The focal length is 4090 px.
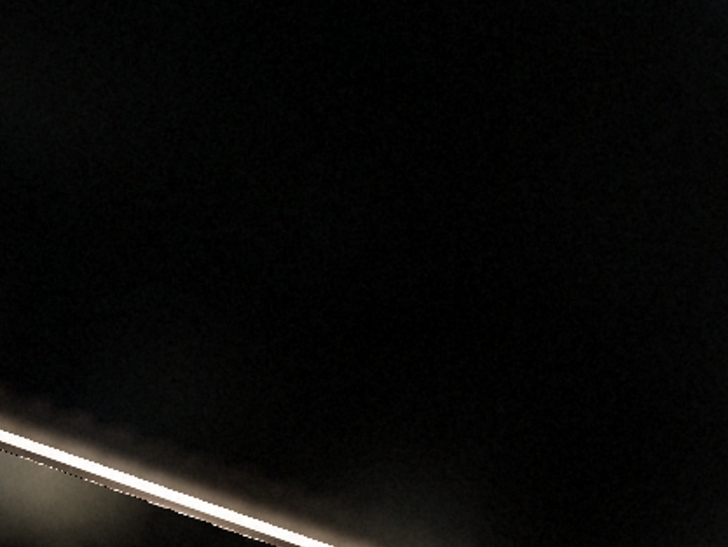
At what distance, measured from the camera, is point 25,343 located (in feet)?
11.958

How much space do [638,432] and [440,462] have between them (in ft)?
0.606

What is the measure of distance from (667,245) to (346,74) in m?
0.304

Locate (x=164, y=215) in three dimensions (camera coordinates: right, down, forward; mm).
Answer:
(-172, -50, 3535)

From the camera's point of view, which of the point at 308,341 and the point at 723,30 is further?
the point at 308,341

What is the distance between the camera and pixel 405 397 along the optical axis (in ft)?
11.709

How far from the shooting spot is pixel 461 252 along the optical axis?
3.476 meters

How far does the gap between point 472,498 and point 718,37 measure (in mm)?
526

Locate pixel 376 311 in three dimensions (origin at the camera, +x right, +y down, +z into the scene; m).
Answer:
(0.011, 0.033, 3.530)

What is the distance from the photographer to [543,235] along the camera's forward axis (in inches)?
135.69

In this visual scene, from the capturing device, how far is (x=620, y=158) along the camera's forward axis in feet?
11.117

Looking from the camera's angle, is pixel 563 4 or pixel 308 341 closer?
pixel 563 4

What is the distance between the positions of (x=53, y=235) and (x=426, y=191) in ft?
1.144

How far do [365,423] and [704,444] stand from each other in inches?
11.88

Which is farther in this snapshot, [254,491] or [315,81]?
[254,491]

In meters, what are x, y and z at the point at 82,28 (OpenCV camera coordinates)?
(-0.237, -0.206, 3.458)

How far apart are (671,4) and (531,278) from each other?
0.298 metres

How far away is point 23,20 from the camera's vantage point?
3.469 metres

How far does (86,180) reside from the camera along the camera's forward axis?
139.26 inches

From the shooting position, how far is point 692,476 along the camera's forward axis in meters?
3.534

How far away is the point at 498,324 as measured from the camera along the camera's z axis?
350.5 centimetres
